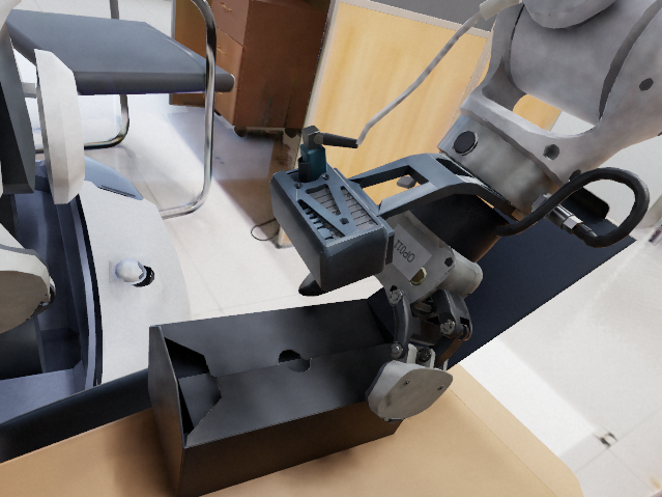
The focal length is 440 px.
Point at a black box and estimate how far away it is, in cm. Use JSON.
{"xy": [313, 409], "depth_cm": 28.3}
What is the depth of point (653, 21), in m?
0.188
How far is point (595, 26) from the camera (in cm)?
20.5
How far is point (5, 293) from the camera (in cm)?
18.5
